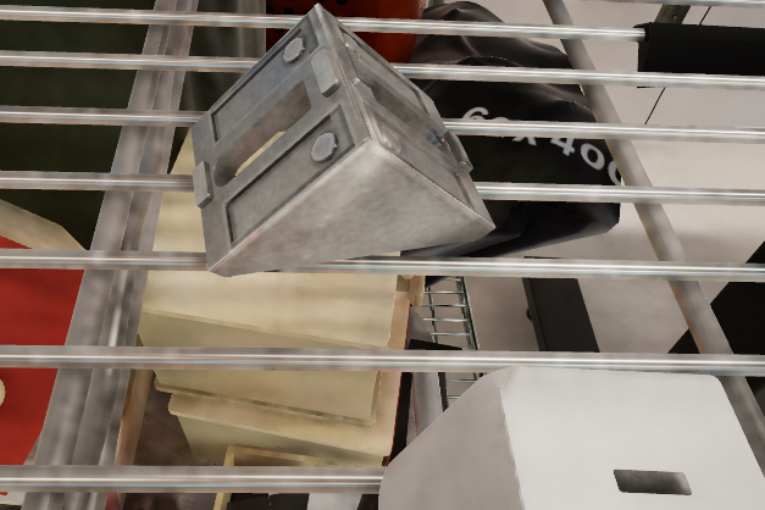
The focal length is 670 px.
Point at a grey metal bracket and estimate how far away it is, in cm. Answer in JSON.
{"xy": [389, 193], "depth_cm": 11.3}
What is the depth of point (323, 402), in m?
0.419
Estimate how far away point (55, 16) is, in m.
0.175
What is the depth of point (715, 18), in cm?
109.0
